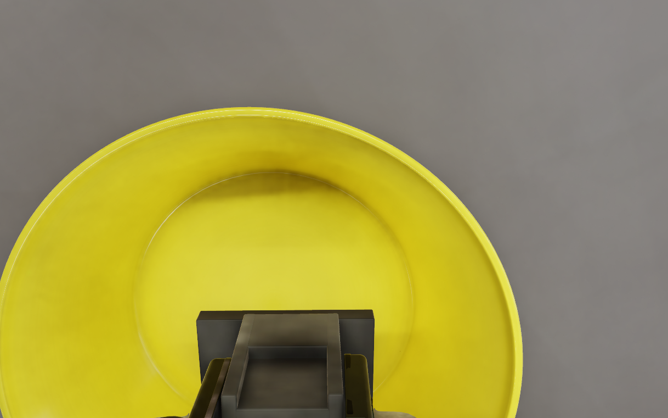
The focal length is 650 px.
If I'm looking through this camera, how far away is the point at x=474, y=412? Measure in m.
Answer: Around 0.235 m
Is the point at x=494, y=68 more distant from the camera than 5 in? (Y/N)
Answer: Y
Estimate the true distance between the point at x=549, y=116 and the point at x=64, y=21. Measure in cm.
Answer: Around 19.5 cm
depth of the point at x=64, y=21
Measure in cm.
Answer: Around 25.1 cm
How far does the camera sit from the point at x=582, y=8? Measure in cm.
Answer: Around 25.1 cm
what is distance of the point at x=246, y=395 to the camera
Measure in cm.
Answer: Around 17.1 cm
